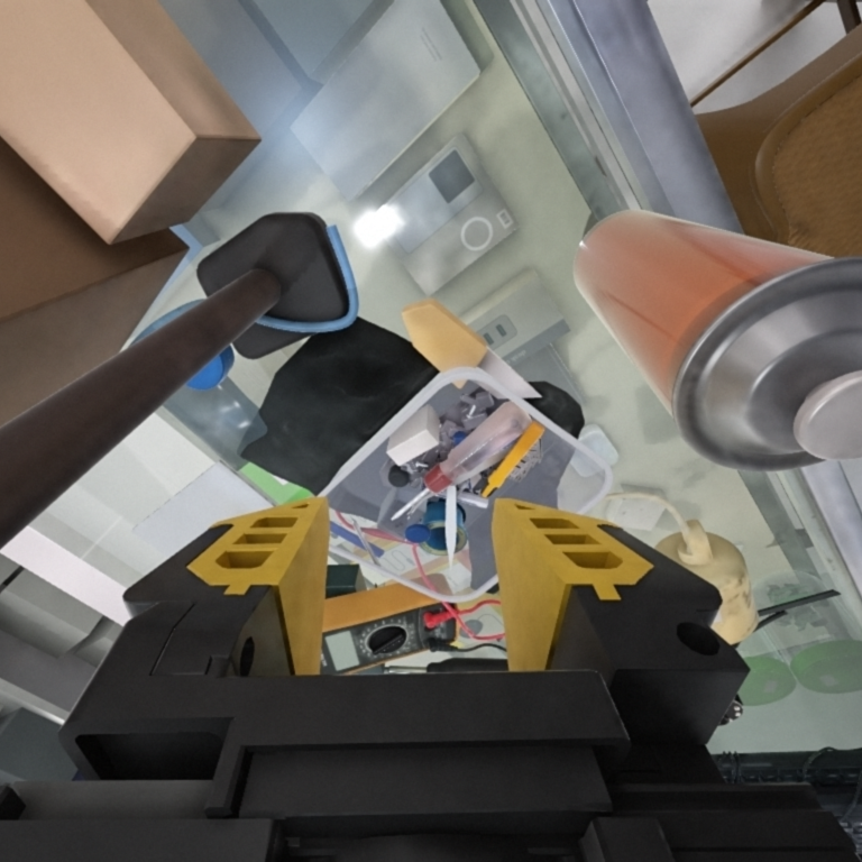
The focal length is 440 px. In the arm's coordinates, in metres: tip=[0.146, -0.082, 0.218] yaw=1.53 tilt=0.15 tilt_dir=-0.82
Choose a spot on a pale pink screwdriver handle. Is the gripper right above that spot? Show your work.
Pale pink screwdriver handle: pixel (478, 451)
Going straight down, the gripper lands at: (431, 338)
Offset right in the image ≈ 0.035 m
Offset up in the image ≈ -0.068 m
Image right, in the arm's axes = (cos(yaw), sin(yaw)) = (cos(1.53), sin(1.53)) = (0.041, 0.999)
Image up, in the arm's axes = (-sin(yaw), cos(yaw)) = (-0.999, 0.041)
Move = offset right · image right + offset up · image up = 0.035 · (0.041, 0.999) + (-0.068) · (-0.999, 0.041) = (0.069, 0.032) m
Target = tip + move = (0.146, -0.082) + (0.069, 0.032) = (0.215, -0.050) m
Distance to move = √(0.069² + 0.032²) = 0.076 m
Lined up (within 0.02 m)? 0.076 ≥ 0.02, so no
